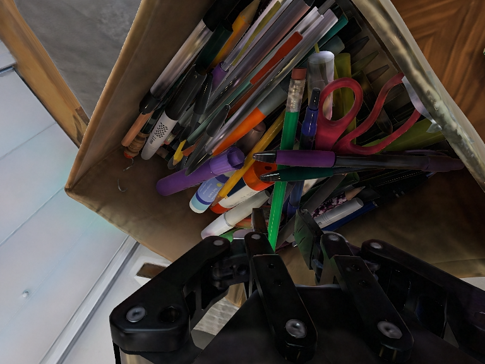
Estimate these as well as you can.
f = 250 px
the scissors at (325, 139) sideways distance from gripper: right 31 millimeters
remaining stroke from the jaw tips to the scissors at (325, 139): 10 millimeters
vertical gripper jog to the black white marker at (185, 101) in wrist frame: up 79 millimeters
wrist-cam fingertip alignment to point (236, 151): left 28 millimeters and up 44 millimeters
gripper translation to the white glue pen at (215, 226): left 50 millimeters, down 42 millimeters and forward 79 millimeters
the black white marker at (185, 101) side-to-side offset from the jaws: left 63 millimeters
the clear black pen at (180, 60) side-to-side offset from the jaws: left 63 millimeters
point (254, 168) horizontal offset from tool tip: left 13 millimeters
